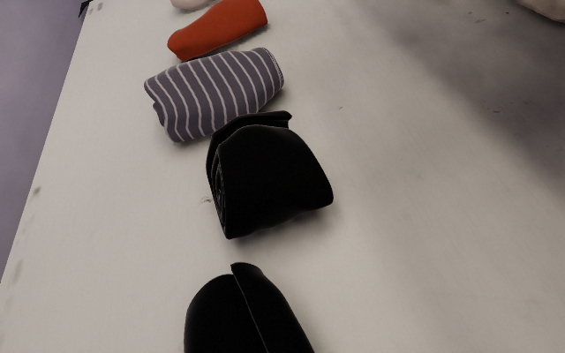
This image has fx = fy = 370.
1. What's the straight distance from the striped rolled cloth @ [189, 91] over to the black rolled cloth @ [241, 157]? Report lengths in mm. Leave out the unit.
114
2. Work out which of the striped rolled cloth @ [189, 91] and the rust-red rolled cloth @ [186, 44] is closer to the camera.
striped rolled cloth
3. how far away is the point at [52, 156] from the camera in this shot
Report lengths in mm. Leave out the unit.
366
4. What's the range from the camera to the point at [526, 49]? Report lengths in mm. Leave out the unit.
259
